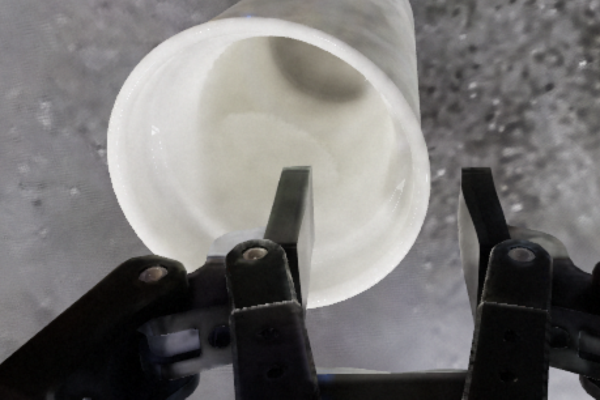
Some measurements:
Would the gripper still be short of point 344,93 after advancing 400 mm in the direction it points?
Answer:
No
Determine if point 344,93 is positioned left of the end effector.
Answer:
Yes
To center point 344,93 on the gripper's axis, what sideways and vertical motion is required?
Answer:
Left 17 mm; down 29 mm
